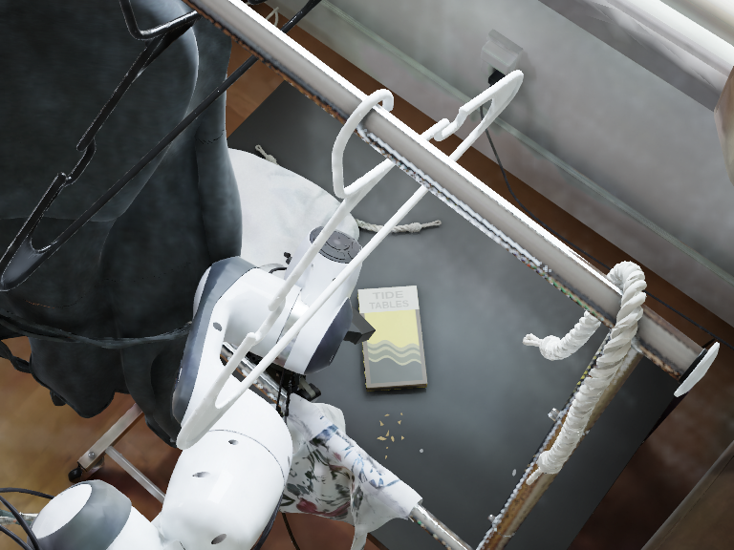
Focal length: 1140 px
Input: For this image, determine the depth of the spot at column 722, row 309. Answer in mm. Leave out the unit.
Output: 2418
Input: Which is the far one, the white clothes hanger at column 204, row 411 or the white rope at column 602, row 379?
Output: white clothes hanger
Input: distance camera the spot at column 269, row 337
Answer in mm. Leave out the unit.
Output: 1332
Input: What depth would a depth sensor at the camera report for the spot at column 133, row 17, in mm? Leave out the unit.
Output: 790
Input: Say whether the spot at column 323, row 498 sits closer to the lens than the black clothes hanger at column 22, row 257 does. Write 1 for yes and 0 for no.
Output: 0
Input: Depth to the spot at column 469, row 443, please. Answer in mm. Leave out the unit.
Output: 1851
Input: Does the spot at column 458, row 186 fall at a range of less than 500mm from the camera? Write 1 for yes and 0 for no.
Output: 0
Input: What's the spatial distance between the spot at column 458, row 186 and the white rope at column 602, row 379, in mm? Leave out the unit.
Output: 142
